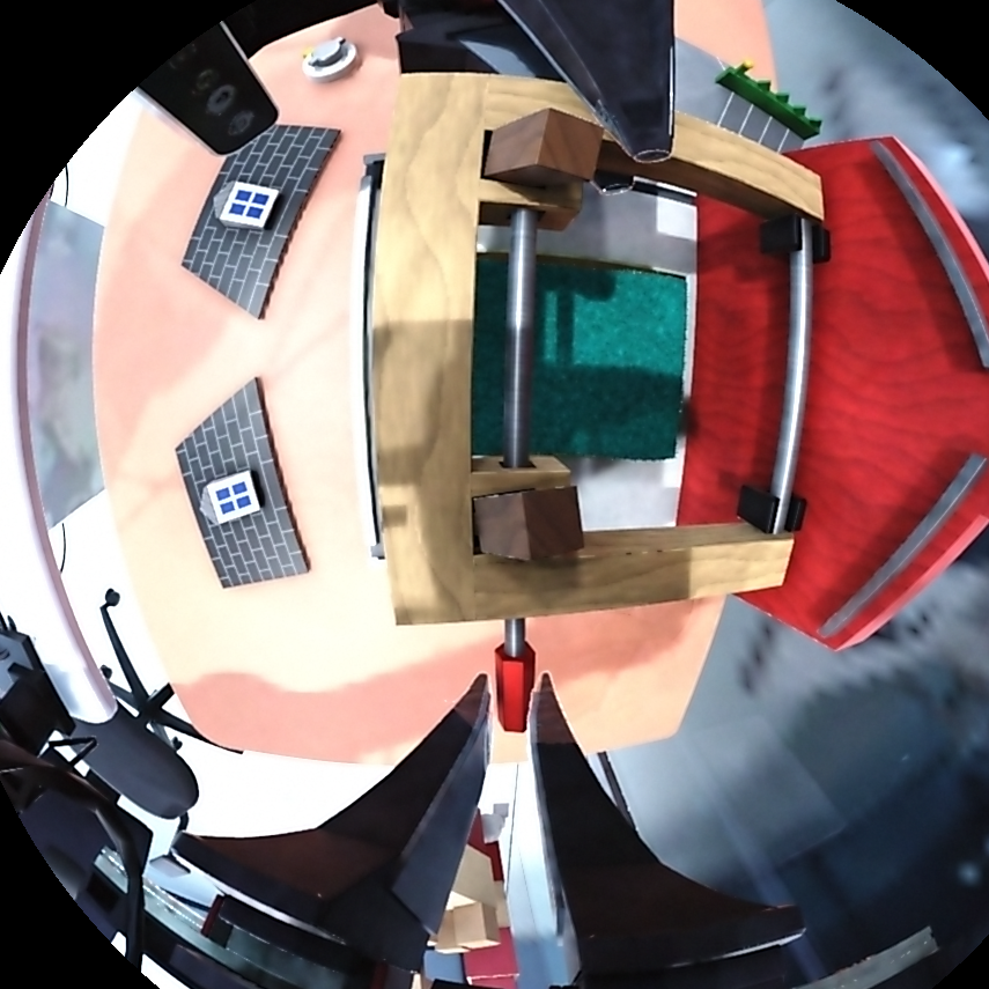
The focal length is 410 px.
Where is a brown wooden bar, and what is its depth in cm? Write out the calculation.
Pixel: (516, 516)
Edge pixels: (522, 491), (531, 560)
Size in the image = √((531 - 522)² + (560 - 491)²) = 70 px
Actual size ≈ 1.0 cm
Depth = focal length × actual size / size in the image = 410 × 1.0 / 70 = 5.9 cm
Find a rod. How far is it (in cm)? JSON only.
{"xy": [519, 251], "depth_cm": 6.4}
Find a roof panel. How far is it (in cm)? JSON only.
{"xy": [228, 459], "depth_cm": 18.4}
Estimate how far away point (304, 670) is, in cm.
24.7
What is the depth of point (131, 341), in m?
0.142
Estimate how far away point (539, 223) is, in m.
0.068
